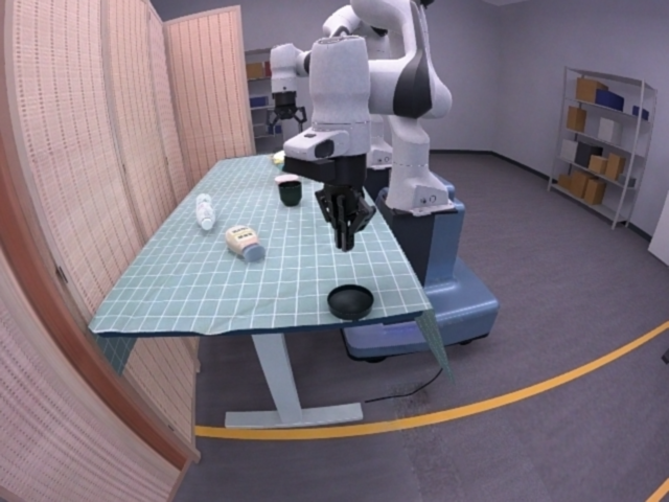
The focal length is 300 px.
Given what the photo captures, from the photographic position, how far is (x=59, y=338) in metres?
0.41

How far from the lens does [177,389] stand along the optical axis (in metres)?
0.92

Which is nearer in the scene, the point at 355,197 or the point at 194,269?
the point at 355,197

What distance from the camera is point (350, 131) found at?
0.38 meters

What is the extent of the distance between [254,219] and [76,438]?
793 millimetres

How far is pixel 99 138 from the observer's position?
61.9 centimetres

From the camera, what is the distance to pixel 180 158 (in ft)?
5.21

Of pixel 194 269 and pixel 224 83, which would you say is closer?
pixel 194 269

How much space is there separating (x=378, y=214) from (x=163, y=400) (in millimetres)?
917

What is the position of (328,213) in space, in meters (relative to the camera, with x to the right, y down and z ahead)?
(-0.010, -0.062, 0.496)

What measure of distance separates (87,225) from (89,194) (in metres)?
0.09

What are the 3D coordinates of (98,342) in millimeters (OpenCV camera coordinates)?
(-524, 203, 492)

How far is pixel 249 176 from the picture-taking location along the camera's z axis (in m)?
1.27

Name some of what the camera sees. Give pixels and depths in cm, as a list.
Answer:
- black round container (292, 188): 88.5 cm
- clear water bottle (203, 210): 79.6 cm
- black round dice tray (346, 296): 54.5 cm
- beige sauce bottle (239, 241): 67.2 cm

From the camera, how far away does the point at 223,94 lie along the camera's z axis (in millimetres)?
1485

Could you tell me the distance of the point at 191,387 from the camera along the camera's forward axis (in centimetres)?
108.3

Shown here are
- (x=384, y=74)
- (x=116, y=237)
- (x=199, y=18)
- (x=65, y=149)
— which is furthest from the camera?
(x=199, y=18)

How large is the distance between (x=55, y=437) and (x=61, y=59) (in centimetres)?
86.1
